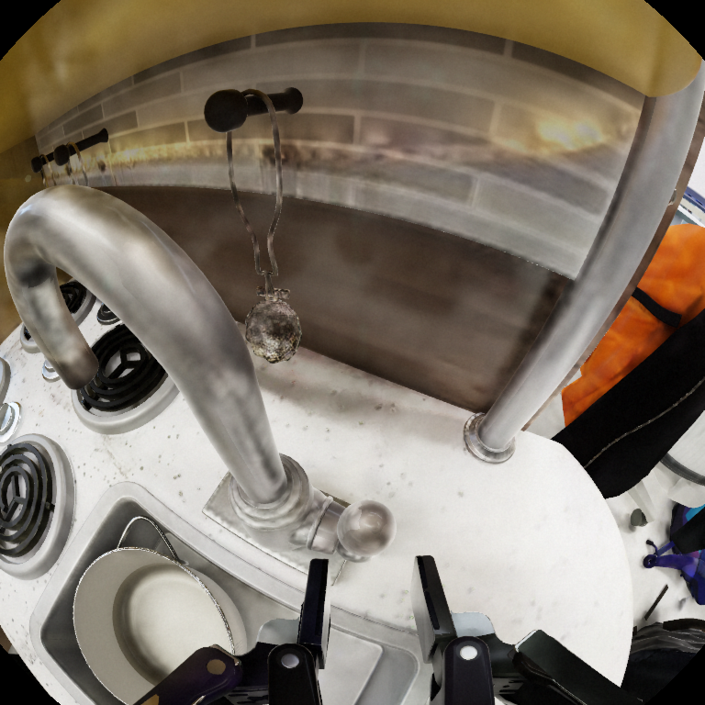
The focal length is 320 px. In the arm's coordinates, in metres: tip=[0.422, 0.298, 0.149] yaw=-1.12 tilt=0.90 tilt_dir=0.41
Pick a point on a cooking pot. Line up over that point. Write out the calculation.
Cooking pot: at (162, 614)
Where the gripper would land: (356, 576)
Offset right in the picture: about -0.154 m
Offset up in the picture: about -0.057 m
Picture right, in the arm's axes = (cos(yaw), sin(yaw)) = (cos(-1.12), sin(-1.12)) = (0.436, -0.900)
Picture up, in the arm's axes = (-sin(yaw), cos(yaw)) = (0.900, 0.436)
Move = offset right * picture right + offset up * picture up = -0.154 * (0.436, -0.900) + (-0.057) * (0.900, 0.436) = (-0.118, 0.114) m
Target = tip + move = (0.422, 0.298) + (-0.118, 0.114) = (0.304, 0.412) m
Length of the move = sqrt((-0.118)^2 + 0.114^2) = 0.164 m
Lined up before the move (within 0.02 m)? 0.164 >= 0.02, so no
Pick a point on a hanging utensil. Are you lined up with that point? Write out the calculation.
Hanging utensil: at (274, 323)
Where the gripper would land: (356, 576)
Offset right in the picture: about -0.054 m
Offset up in the picture: about 0.134 m
Picture right, in the arm's axes = (cos(yaw), sin(yaw)) = (cos(-1.12), sin(-1.12)) = (0.436, -0.900)
Picture up, in the arm's axes = (-sin(yaw), cos(yaw)) = (0.900, 0.436)
Move = offset right * picture right + offset up * picture up = -0.054 * (0.436, -0.900) + 0.134 * (0.900, 0.436) = (0.097, 0.107) m
Target = tip + move = (0.422, 0.298) + (0.097, 0.107) = (0.519, 0.405) m
Length of the move = sqrt(0.097^2 + 0.107^2) = 0.144 m
Lined up (within 0.02 m)? 0.144 >= 0.02, so no
